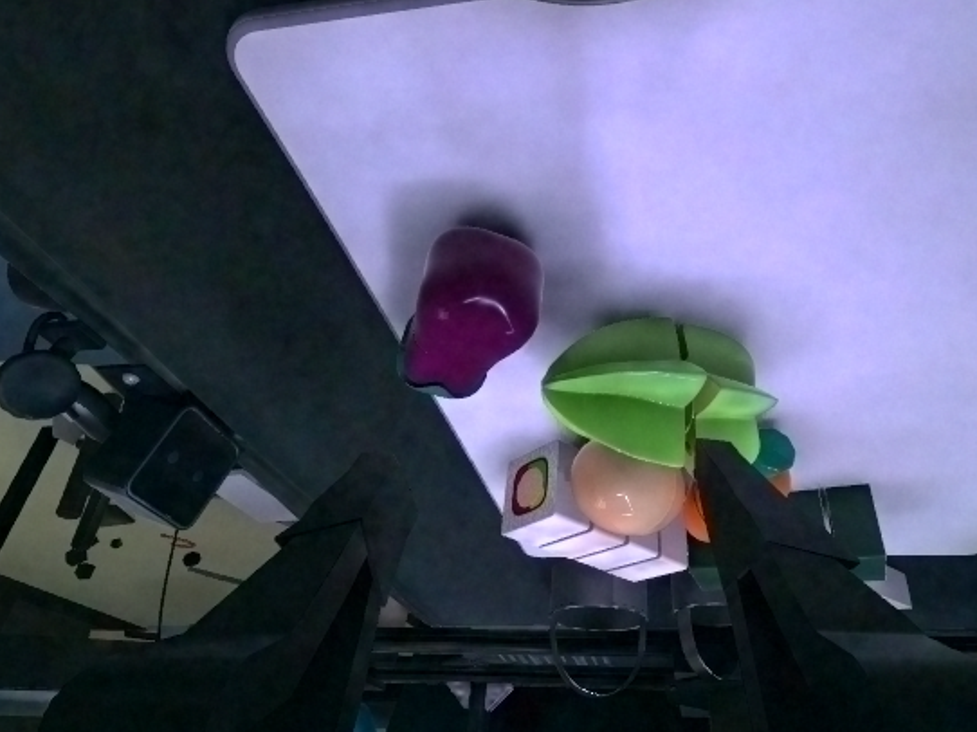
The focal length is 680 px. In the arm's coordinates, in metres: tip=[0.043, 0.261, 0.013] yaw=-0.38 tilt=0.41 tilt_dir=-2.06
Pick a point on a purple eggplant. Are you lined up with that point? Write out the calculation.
Purple eggplant: pixel (482, 320)
Where the gripper would land: (568, 230)
Gap right in the picture ≈ -0.022 m
Gap up in the picture ≈ -0.004 m
Picture right, in the arm's axes = (cos(yaw), sin(yaw)) = (cos(-0.38), sin(-0.38)) = (0.929, -0.371)
Picture up, in the arm's axes = (-sin(yaw), cos(yaw)) = (0.371, 0.929)
Move = gap right × picture right + gap up × picture up = -0.022 × (0.929, -0.371) + (-0.004) × (0.371, 0.929) = (-0.022, 0.004) m
Goal = tip + move = (0.043, 0.261) + (-0.022, 0.004) = (0.021, 0.265) m
Distance to move = √((-0.022)² + 0.004²) = 0.022 m
Lined up (within 0.02 m)? 0.022 ≥ 0.02, so no
